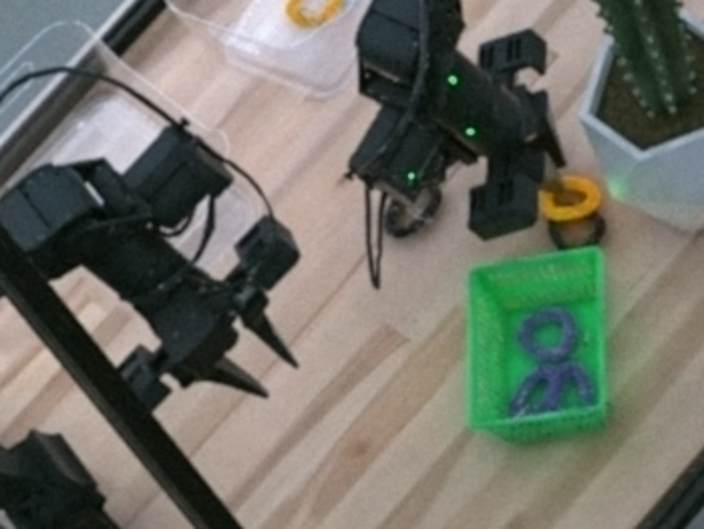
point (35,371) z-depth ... 11.0 feet.
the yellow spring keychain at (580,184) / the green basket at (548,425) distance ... 0.8 feet.
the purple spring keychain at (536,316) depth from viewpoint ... 10.5 feet.
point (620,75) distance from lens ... 10.3 feet.
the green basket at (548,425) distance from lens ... 10.2 feet.
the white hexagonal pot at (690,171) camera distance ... 10.1 feet.
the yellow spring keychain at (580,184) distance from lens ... 10.7 feet.
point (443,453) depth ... 10.4 feet.
